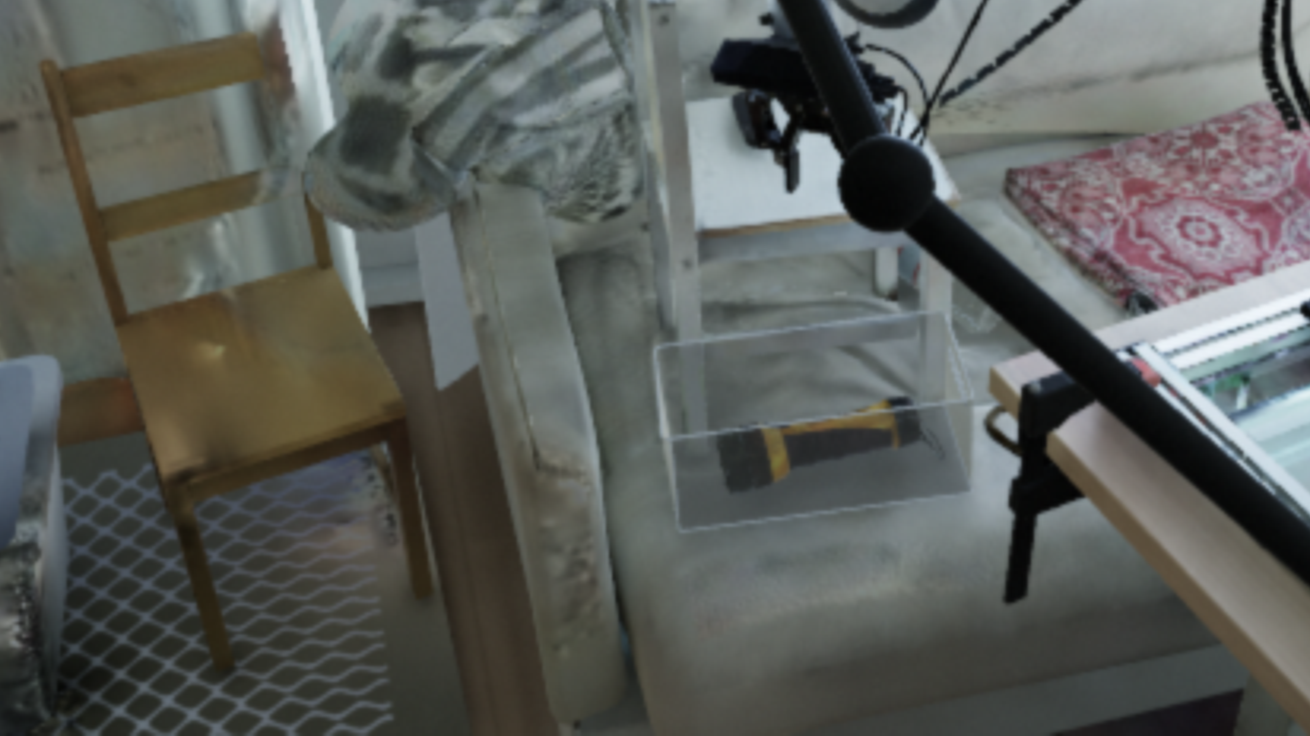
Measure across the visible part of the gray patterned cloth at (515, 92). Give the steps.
True span: about 9.2 cm
Endpoints: (496, 57), (535, 129)
Span in pixels = sqrt((535 - 496)^2 + (129 - 57)^2) = 82 px
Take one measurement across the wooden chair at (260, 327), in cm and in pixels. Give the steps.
True span: about 27.4 cm
Endpoints: (127, 366), (351, 302)
Span in pixels = sqrt((351 - 127)^2 + (366 - 302)^2) = 233 px
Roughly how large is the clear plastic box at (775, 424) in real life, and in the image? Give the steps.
True span: about 29.6 cm
Endpoints: (663, 439), (973, 399)
Span in pixels = sqrt((973 - 663)^2 + (439 - 399)^2) = 313 px
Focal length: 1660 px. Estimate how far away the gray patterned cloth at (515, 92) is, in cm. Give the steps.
Depth = focal length * true span / span in pixels = 1660 * 9.2 / 82 = 186.2 cm
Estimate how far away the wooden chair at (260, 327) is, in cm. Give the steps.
Depth = focal length * true span / span in pixels = 1660 * 27.4 / 233 = 195.2 cm
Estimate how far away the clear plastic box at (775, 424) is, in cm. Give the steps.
Depth = focal length * true span / span in pixels = 1660 * 29.6 / 313 = 157.0 cm
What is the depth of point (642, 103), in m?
1.812
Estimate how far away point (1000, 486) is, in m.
1.663
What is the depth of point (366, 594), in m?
2.131
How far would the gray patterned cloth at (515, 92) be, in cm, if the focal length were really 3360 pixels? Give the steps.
Depth = focal length * true span / span in pixels = 3360 * 9.2 / 82 = 377.0 cm
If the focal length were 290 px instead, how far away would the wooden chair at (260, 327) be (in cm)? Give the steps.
Depth = focal length * true span / span in pixels = 290 * 27.4 / 233 = 34.1 cm
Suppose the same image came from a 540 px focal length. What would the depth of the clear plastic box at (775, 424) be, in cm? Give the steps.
Depth = focal length * true span / span in pixels = 540 * 29.6 / 313 = 51.1 cm
